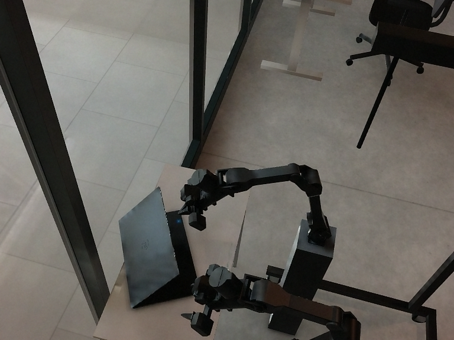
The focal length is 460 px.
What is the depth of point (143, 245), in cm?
167.0
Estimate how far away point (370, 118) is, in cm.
94.3
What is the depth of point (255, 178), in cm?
142.6
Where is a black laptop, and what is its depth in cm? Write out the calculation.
Position in the image: (155, 258)
Endpoints: (143, 199), (166, 301)
Size in the image = √((166 − 143)² + (301 − 199)²) = 105 px
Actual size ≈ 38.9 cm
Depth = focal length × actual size / size in the image = 460 × 38.9 / 105 = 170.4 cm
